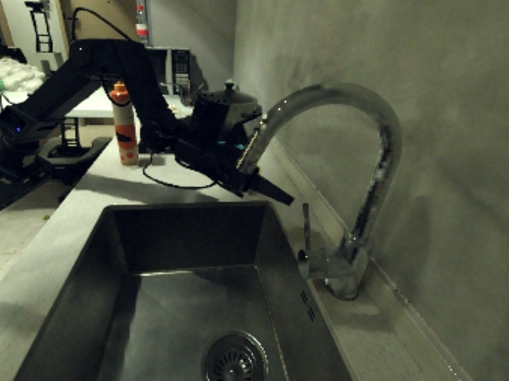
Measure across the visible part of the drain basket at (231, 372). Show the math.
Physical span ≈ 7.8 cm
Edges: (215, 364), (252, 364)
Span in pixels = 252 − 215 = 37 px
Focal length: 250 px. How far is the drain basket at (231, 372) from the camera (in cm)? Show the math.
Depth = focal length × physical span / span in pixels = 250 × 7.8 / 37 = 52.7 cm
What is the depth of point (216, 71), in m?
1.870
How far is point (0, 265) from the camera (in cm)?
136.7
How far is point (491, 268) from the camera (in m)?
0.248
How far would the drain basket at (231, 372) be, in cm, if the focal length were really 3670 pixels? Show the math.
Depth = focal length × physical span / span in pixels = 3670 × 7.8 / 37 = 773.7 cm
